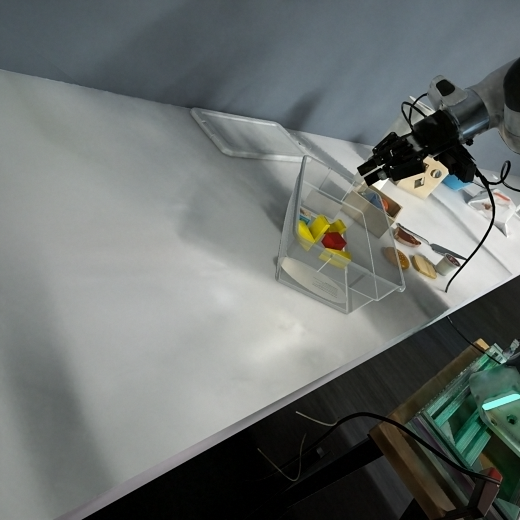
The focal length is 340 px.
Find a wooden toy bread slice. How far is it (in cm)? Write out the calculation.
Pixel: (426, 269)
Edge pixels: (412, 260), (436, 273)
Span in the image = √((436 − 412)² + (273 − 260)²) = 27 px
Actual span ≈ 6.6 cm
Depth = focal length × actual span / span in the image = 340 × 6.6 / 27 = 83.1 cm
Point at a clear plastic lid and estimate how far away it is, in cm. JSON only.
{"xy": [228, 132], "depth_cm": 89.6}
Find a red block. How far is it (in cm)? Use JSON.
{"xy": [332, 243], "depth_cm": 70.2}
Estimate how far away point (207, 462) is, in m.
1.33
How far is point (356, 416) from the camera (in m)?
0.69
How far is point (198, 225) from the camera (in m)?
0.59
